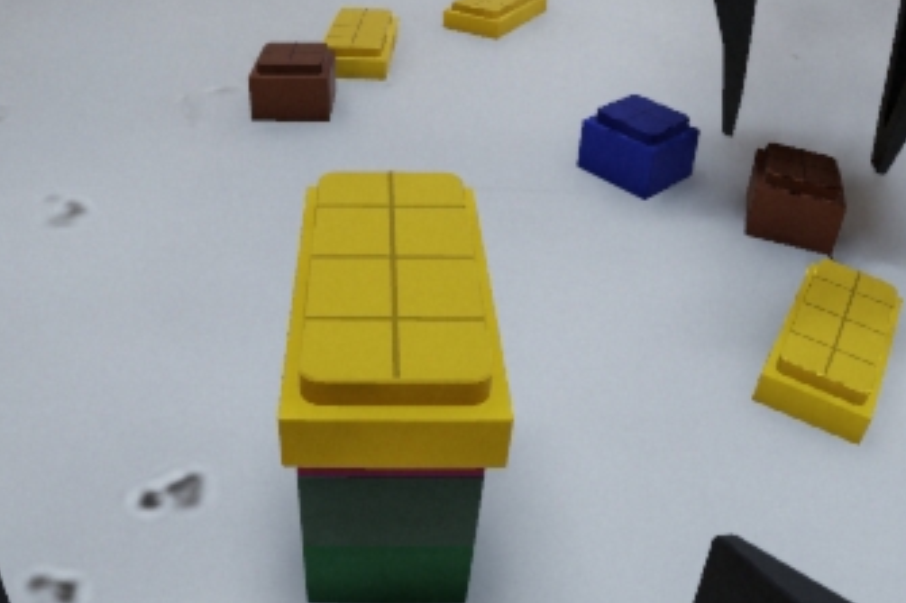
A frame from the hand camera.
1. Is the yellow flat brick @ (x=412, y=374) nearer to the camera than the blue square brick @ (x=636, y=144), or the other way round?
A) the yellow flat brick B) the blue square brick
A) the yellow flat brick
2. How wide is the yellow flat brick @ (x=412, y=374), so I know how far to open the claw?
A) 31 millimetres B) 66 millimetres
A) 31 millimetres
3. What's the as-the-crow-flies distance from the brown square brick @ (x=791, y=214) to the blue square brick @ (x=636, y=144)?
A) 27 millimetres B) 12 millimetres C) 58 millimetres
C) 58 millimetres
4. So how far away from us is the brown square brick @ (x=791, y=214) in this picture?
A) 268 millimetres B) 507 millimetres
A) 268 millimetres
